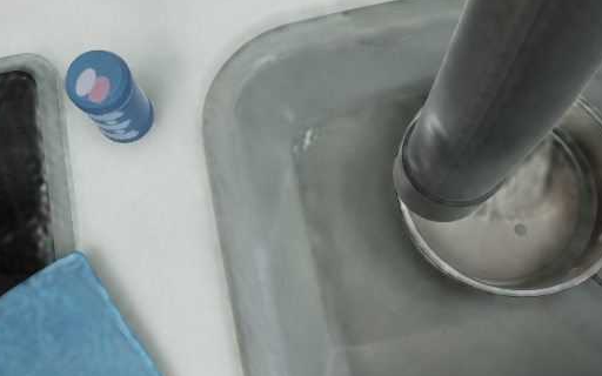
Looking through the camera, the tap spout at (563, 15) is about 0.074 meters away.
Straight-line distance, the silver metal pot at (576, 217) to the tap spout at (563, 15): 0.231 meters.
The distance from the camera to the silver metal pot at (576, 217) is 0.282 meters.
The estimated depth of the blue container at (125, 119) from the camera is 0.210 meters.
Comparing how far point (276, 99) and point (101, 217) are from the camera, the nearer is point (101, 217).
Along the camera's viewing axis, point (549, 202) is 0.284 meters out.
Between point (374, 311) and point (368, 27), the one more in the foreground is point (368, 27).
